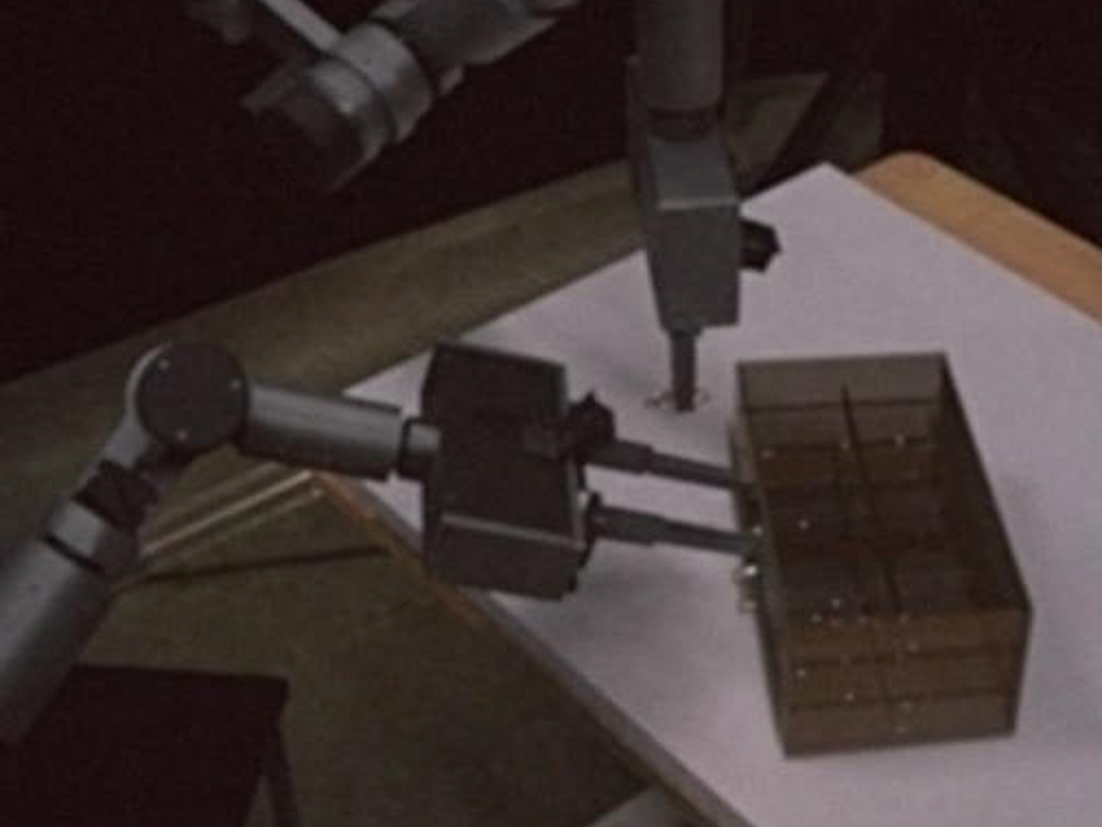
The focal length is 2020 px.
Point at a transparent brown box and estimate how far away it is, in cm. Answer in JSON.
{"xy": [904, 631], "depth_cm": 107.4}
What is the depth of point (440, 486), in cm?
105.9
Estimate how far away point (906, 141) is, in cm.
260.5
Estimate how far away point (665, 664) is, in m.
1.188
